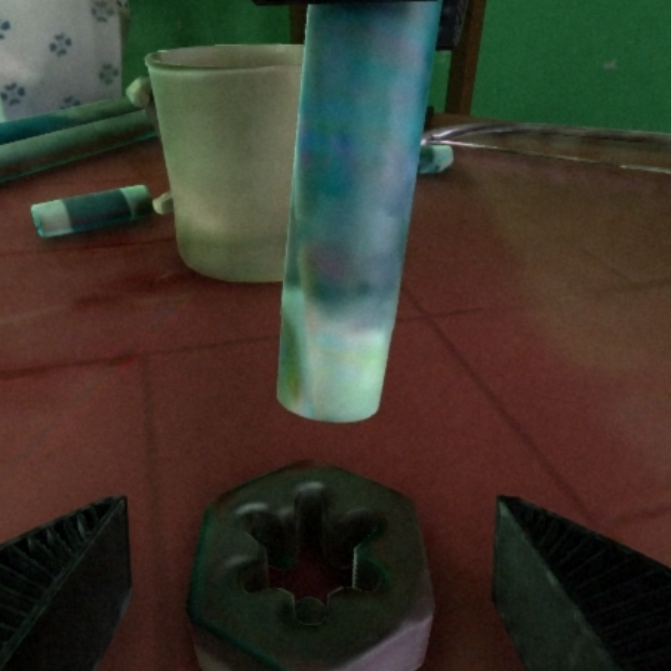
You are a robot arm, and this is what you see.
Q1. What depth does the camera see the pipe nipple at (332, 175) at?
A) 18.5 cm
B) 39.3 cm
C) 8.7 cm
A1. C) 8.7 cm

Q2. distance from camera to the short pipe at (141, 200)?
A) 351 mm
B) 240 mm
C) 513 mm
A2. A) 351 mm

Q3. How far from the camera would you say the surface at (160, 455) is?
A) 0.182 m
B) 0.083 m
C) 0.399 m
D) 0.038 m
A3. A) 0.182 m

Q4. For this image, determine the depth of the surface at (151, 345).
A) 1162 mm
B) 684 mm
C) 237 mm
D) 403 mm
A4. C) 237 mm

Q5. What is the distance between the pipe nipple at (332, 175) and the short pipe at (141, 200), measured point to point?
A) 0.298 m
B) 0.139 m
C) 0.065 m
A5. A) 0.298 m

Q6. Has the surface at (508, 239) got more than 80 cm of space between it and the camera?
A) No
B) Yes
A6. A) No

